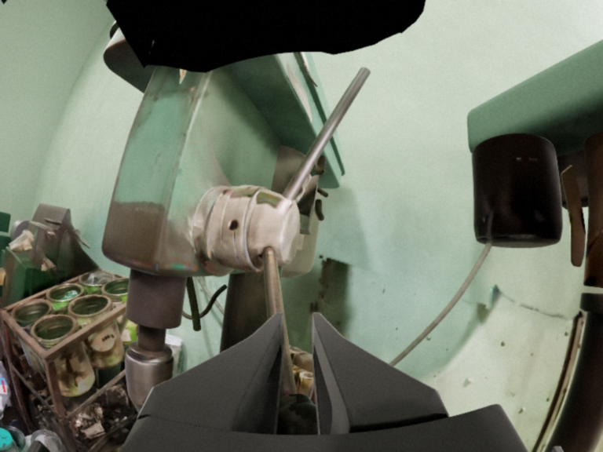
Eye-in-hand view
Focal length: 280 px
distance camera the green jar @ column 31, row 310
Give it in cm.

About 46.9 cm.

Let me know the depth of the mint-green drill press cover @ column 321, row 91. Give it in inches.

About 12.6 in.

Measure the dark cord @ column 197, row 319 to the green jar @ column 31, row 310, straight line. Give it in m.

About 0.620 m.

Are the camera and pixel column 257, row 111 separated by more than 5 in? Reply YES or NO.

YES.

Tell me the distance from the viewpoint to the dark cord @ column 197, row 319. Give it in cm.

About 32.8 cm.

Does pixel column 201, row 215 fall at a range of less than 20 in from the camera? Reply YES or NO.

YES.

